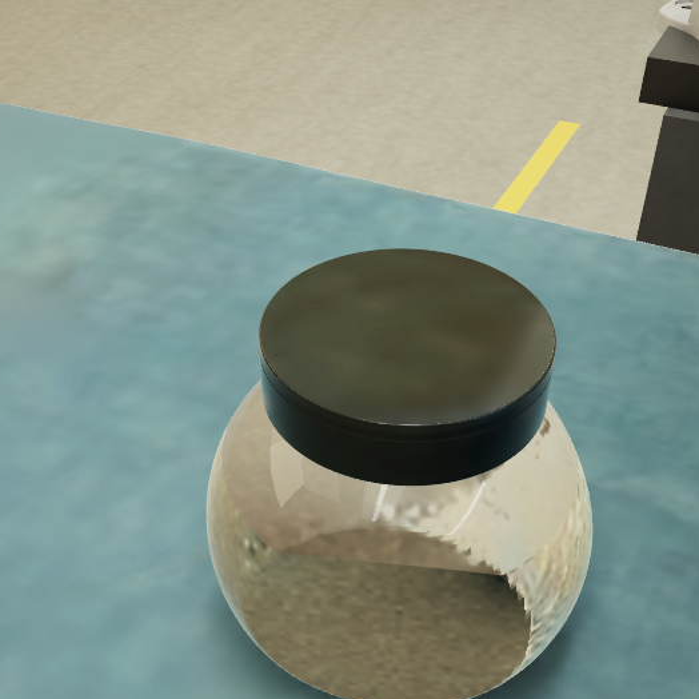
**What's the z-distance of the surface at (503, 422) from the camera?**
0.206 m

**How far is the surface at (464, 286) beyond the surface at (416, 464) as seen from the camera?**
0.032 m

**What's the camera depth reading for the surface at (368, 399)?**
0.205 m

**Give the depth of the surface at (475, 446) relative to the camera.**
0.206 m

